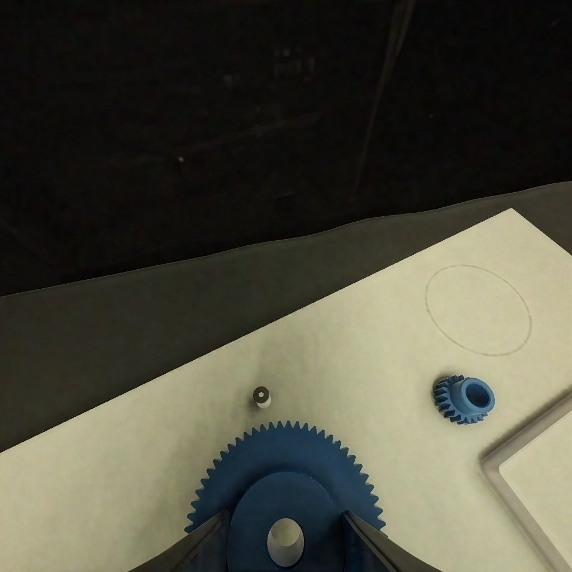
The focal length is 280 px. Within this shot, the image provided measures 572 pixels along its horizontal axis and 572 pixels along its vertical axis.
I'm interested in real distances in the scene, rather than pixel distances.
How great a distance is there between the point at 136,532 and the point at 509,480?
6.40 inches

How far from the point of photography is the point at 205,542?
2.32 inches

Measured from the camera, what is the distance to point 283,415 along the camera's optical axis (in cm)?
14.7

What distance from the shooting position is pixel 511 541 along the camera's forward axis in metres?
0.122

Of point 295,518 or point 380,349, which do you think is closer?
point 295,518

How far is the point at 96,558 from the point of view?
11.9 cm

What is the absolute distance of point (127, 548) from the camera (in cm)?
12.1

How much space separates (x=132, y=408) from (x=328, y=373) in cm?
10.6

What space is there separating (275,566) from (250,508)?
1.4cm

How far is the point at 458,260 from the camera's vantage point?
195 mm

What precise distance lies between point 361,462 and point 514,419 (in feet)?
0.273

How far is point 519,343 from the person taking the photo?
0.544 ft

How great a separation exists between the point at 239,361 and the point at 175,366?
0.039m

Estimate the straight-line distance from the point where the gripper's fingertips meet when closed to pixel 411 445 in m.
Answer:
0.084

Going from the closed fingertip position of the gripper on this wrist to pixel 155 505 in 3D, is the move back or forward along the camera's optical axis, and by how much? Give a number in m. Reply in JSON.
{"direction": "forward", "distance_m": 0.044}

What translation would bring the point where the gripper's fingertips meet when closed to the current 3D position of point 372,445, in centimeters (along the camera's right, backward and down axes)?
(4.4, -5.5, 0.8)

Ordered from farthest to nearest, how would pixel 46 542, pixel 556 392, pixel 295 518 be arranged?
pixel 556 392 > pixel 46 542 > pixel 295 518

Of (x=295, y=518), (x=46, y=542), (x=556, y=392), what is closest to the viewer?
(x=295, y=518)

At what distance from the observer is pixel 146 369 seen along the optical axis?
0.541 feet

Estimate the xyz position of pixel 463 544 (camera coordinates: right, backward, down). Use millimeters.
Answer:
(76, -122, 111)

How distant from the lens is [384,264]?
7.68 inches

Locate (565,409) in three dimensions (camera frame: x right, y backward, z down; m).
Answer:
(0.137, -0.139, 0.061)

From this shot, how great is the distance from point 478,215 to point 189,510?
26.3 centimetres

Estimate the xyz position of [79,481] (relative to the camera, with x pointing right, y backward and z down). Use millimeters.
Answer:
(-97, -133, 91)

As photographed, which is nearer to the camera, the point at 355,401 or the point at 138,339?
the point at 355,401

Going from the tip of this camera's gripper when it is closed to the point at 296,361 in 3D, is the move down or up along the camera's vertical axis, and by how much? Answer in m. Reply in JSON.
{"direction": "up", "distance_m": 0.028}

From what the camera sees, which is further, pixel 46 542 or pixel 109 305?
pixel 109 305
